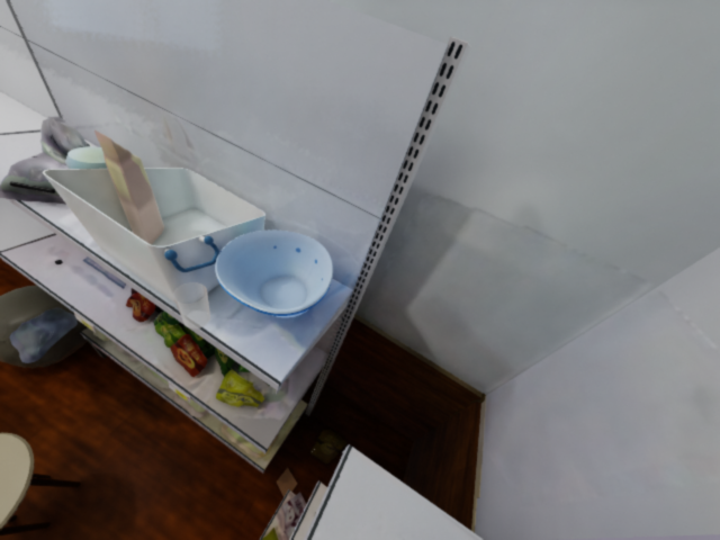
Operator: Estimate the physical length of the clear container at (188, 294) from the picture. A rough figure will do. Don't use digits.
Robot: Nine centimetres.
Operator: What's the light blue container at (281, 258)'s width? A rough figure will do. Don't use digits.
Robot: Twenty-three centimetres.
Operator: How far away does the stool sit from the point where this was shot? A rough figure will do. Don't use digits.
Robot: Seventy-four centimetres.
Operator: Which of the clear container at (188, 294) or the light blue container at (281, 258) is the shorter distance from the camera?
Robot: The clear container.
